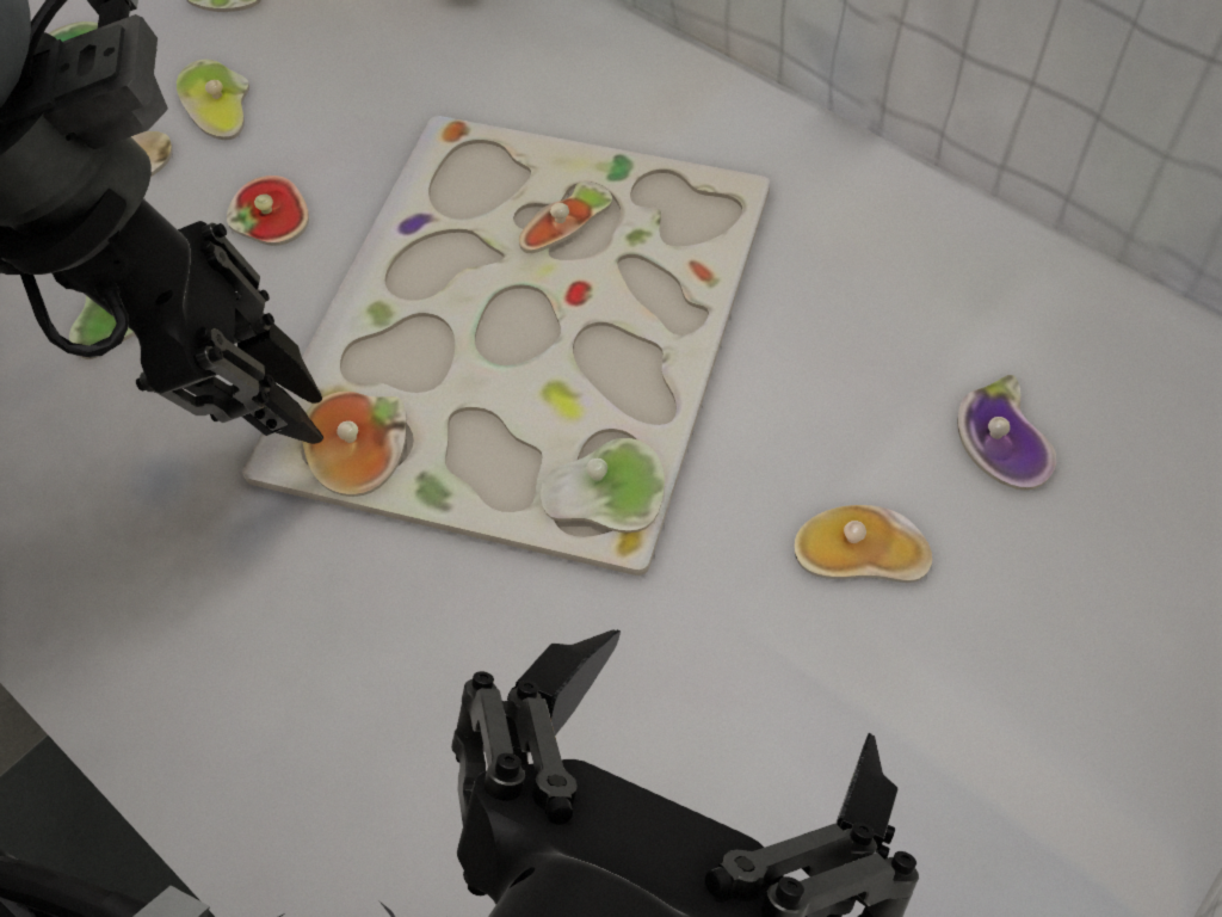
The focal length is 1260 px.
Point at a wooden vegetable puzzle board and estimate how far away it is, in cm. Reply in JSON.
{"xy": [461, 309], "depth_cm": 76.3}
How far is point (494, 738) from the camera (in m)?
0.336
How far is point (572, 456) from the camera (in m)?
0.704
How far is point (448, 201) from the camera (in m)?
0.816
